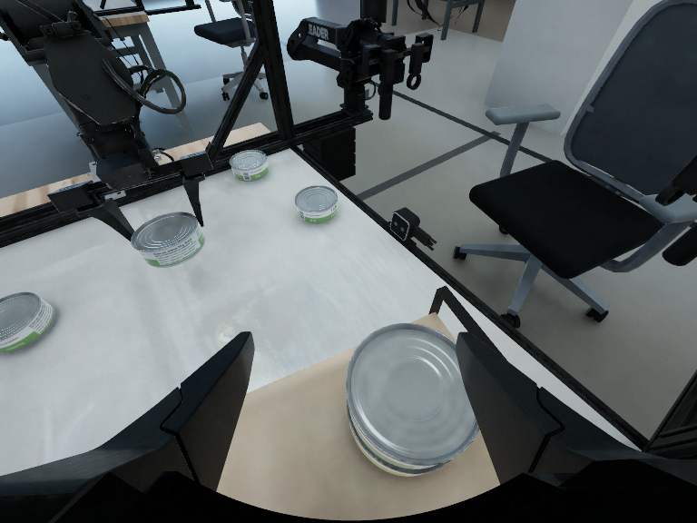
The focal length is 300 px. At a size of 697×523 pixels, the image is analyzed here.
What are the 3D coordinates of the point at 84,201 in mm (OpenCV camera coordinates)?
(-315, -72, 354)

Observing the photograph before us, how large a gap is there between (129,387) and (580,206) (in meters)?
1.397

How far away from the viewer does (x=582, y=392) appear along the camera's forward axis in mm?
383

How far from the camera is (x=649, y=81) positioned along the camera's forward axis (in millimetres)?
982

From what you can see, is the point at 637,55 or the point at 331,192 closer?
the point at 331,192

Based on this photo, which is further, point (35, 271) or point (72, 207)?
point (35, 271)

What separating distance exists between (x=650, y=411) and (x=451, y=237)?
1044mm

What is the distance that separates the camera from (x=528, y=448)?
79mm

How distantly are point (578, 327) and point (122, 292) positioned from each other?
1.626 m

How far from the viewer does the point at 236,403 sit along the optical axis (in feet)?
0.343

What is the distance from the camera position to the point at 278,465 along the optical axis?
21.5cm

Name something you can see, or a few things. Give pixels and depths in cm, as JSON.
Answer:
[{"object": "chair", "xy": [542, 210], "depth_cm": 108.8}, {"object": "tuna can", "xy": [152, 237], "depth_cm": 40.5}]

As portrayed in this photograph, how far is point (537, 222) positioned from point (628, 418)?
78.1 cm

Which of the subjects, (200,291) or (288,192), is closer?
(200,291)

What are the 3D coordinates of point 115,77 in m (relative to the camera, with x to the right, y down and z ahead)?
(-0.211, -0.167, 0.269)

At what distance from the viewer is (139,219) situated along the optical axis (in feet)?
2.005

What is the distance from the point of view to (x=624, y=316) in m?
1.335

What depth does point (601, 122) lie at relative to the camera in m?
1.112
